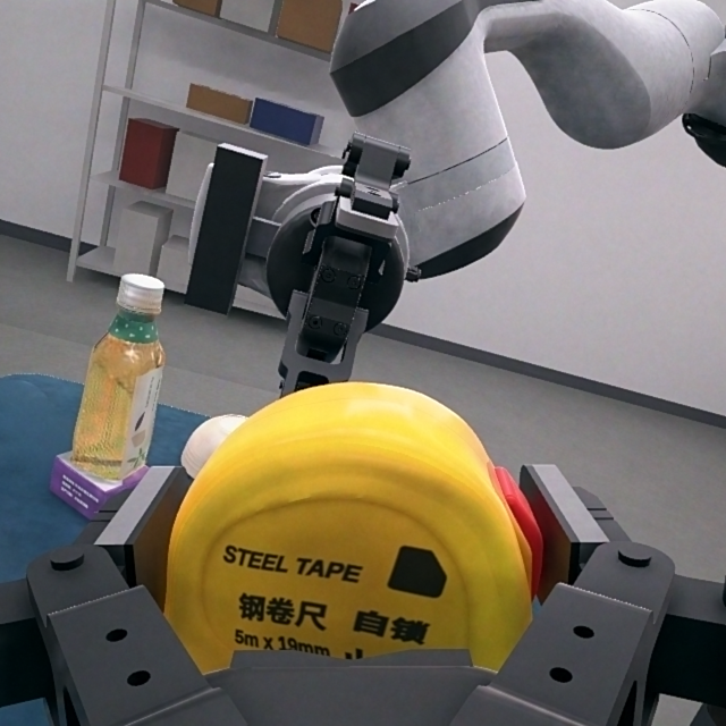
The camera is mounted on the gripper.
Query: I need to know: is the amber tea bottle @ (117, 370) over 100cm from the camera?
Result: no
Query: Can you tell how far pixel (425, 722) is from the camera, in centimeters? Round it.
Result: 8
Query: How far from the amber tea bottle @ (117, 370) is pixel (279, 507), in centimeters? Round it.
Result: 56
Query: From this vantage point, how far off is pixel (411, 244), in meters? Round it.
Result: 0.47
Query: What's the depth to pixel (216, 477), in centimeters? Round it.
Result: 12
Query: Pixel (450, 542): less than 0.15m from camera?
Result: yes
